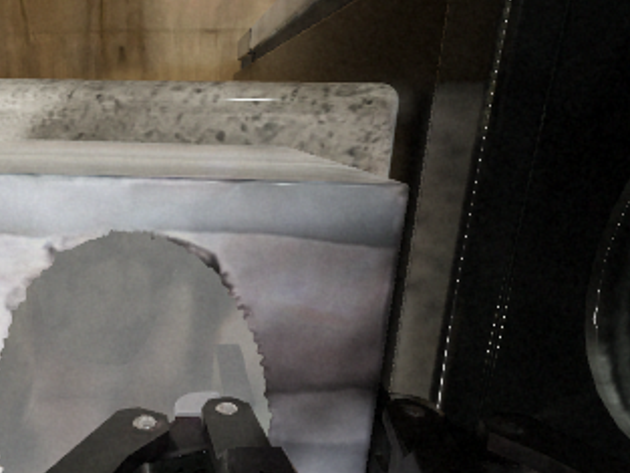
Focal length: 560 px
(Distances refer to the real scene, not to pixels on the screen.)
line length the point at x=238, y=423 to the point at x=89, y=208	5 cm.
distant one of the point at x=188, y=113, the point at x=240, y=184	The point at x=188, y=113.
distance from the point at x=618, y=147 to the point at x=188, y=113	15 cm.
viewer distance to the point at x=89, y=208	11 cm.
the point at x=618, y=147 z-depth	22 cm.
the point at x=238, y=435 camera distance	11 cm.
